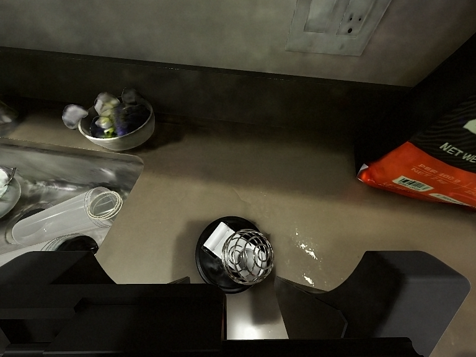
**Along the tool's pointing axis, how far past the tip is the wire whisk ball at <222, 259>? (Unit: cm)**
2.0 cm

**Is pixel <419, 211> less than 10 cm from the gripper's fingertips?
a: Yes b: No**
b

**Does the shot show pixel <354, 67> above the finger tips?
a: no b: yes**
b

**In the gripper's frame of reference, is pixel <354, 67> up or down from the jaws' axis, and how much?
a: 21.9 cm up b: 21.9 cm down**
a

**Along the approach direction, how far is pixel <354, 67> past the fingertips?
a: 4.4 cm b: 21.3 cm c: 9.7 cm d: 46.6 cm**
b

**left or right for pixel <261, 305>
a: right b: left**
a

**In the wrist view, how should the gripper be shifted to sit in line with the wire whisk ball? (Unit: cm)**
1.0 cm left, 0.4 cm up

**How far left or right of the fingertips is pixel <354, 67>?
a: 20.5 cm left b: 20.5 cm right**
b

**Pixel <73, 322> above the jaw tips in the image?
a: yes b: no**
b

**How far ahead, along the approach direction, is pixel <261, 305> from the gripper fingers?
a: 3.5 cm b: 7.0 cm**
a

